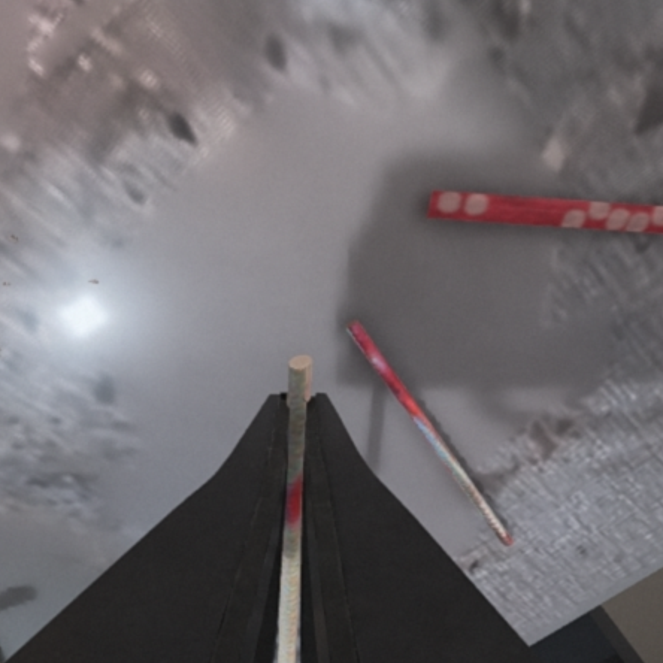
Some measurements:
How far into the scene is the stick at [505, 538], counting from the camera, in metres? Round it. 0.18m from the camera.
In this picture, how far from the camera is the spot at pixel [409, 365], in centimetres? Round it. It's about 15cm away.
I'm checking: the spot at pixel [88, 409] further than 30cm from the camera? No.
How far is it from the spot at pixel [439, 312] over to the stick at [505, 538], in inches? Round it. I get 4in.
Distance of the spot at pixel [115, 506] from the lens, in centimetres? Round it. Somewhere near 16cm.
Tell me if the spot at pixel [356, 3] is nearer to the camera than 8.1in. Yes.
